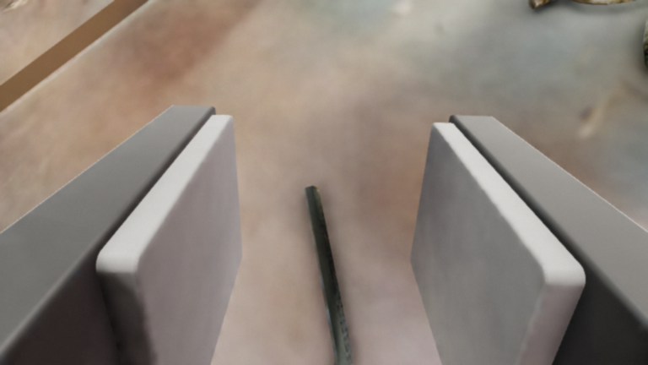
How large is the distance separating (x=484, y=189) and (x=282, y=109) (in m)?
0.167

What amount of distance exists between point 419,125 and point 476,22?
61 mm

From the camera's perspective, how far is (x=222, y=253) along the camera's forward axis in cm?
5.7

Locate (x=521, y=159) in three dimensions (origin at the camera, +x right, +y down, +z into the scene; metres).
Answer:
(0.023, -0.003, 0.047)

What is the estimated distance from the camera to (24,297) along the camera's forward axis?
0.025m

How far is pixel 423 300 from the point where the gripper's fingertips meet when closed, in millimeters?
23

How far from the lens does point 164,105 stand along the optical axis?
8.58 inches

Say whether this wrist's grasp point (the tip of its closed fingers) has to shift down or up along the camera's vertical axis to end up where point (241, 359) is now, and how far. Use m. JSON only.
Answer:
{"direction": "down", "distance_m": 0.069}

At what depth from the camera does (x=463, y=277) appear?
0.047 meters

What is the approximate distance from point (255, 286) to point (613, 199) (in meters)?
0.145

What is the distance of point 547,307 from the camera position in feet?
0.103

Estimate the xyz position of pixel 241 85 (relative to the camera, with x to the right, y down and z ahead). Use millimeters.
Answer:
(-43, -51, 211)

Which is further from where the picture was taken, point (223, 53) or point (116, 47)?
point (116, 47)

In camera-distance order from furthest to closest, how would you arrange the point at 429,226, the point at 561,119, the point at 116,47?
the point at 116,47 > the point at 561,119 > the point at 429,226

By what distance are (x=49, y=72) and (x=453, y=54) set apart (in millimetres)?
235

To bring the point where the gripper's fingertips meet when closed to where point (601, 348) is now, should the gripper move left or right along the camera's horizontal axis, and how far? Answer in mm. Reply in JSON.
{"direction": "right", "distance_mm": 19}

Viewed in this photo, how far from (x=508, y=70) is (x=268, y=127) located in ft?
0.373

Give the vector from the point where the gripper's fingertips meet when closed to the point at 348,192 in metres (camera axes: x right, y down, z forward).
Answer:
(0.010, 0.002, 0.109)

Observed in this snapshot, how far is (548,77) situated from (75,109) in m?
0.247

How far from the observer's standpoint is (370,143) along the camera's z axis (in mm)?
183

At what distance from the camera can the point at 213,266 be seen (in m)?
0.052

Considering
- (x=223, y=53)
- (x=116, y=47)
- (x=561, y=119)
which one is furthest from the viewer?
(x=116, y=47)

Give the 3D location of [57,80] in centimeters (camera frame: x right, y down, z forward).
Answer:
(-16.1, -6.1, 24.3)

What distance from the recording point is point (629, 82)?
168 millimetres

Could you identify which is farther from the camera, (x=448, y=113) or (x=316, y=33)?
(x=316, y=33)

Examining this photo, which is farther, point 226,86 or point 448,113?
point 226,86

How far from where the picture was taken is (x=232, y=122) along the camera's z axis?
0.201 feet
